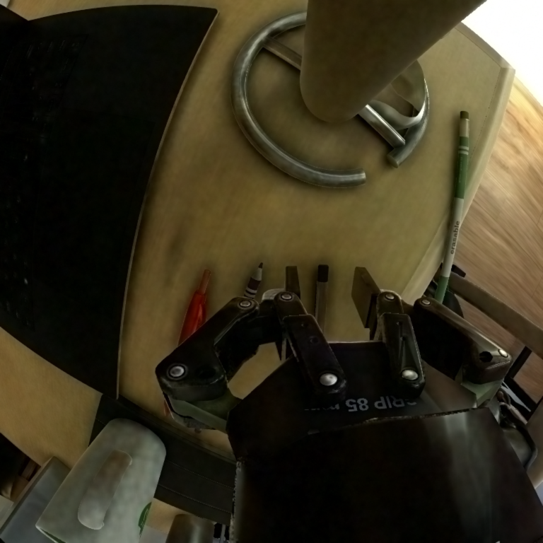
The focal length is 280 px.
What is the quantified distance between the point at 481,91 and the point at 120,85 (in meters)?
0.278

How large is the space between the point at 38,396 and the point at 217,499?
28.2 centimetres

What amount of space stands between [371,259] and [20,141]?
1.035ft

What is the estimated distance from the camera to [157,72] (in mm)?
142

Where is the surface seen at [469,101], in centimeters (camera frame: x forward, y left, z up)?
(14.8, -15.5, 13.4)

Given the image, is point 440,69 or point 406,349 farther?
point 440,69

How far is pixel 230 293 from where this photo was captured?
199mm

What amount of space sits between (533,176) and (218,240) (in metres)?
1.482

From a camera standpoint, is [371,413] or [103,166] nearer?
[371,413]

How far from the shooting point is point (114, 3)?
13.1cm

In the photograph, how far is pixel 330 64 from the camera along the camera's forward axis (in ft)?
0.275

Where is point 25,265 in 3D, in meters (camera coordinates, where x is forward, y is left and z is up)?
(0.186, 0.230, 0.006)

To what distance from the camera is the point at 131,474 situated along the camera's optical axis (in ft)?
0.566

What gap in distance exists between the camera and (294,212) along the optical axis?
18.1 cm

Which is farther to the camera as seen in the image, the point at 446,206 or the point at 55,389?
the point at 55,389

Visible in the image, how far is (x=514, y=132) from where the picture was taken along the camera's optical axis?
0.778 meters

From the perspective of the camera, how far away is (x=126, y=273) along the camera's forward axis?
0.183 metres
